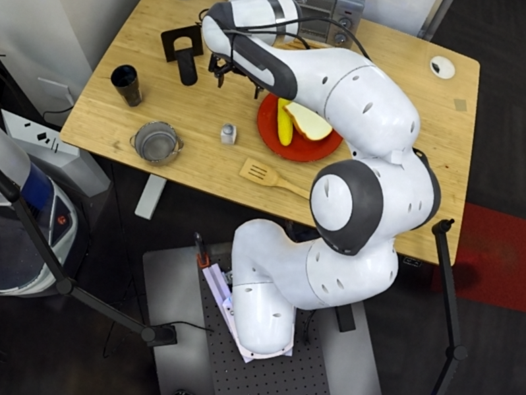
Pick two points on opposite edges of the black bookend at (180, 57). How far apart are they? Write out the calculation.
True span ~ 11.7 cm
Edges: (166, 60), (203, 53)
Span in pixels = sqrt((203 - 166)**2 + (60 - 53)**2) = 38 px
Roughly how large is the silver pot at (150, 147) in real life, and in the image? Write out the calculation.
True span ~ 12.0 cm
Edges: (140, 157), (174, 129)
Span in pixels = sqrt((174 - 140)**2 + (157 - 129)**2) = 44 px
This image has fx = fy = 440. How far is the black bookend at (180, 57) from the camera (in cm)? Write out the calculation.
Distance from the camera = focal length * true span / span in pixels = 440 * 11.7 / 38 = 135.5 cm
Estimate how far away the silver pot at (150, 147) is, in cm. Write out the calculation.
Distance from the camera = focal length * true span / span in pixels = 440 * 12.0 / 44 = 120.0 cm
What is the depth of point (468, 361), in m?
1.858
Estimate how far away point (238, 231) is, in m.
0.803
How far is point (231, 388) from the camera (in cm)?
104.6
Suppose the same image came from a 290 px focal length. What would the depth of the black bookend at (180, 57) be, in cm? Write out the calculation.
Distance from the camera = focal length * true span / span in pixels = 290 * 11.7 / 38 = 89.3 cm
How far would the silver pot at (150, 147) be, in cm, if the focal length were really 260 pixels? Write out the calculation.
Distance from the camera = focal length * true span / span in pixels = 260 * 12.0 / 44 = 70.9 cm
